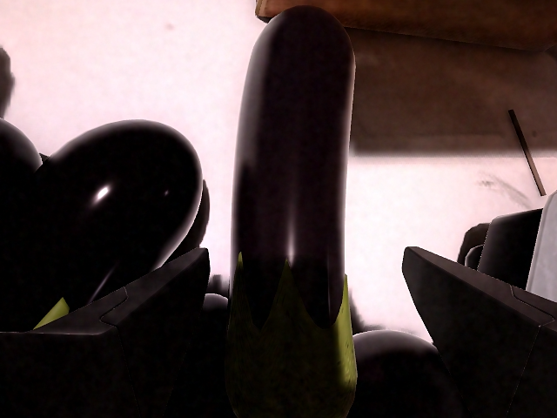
Which ways, and how much each, should the gripper shift so its fingertips land on the thin brown strip?
1) right by 0.198 m, up by 0.021 m, forward by 0.167 m
2) left by 0.198 m, down by 0.021 m, forward by 0.167 m
3) right by 0.198 m, down by 0.021 m, forward by 0.167 m
4) left by 0.198 m, up by 0.021 m, forward by 0.167 m

1

Could you estimate how far point (112, 115) is from the fingertips of the gripper?
1) 0.140 m
2) 0.244 m

1

Which direction along each gripper axis, and how far, to get the fingertips on the purple eggplant at (298, 169)?
1) left by 0.002 m, up by 0.029 m, forward by 0.023 m
2) left by 0.002 m, down by 0.029 m, forward by 0.023 m

1

Distance, please: fingertips to point (392, 57).
1) 0.205 m
2) 0.086 m
3) 0.318 m
4) 0.133 m

1

